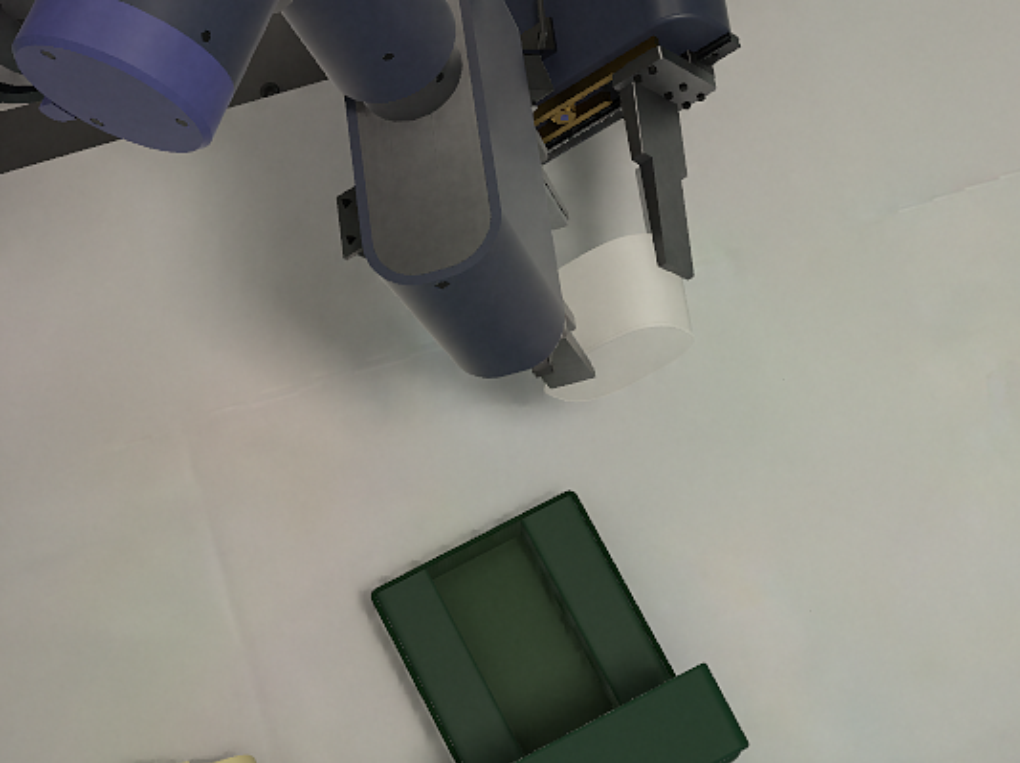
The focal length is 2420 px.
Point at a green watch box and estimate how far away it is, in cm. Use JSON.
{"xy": [527, 628], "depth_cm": 109.9}
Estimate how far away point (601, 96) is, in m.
1.030
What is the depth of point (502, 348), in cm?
83.8
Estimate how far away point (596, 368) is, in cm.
98.7
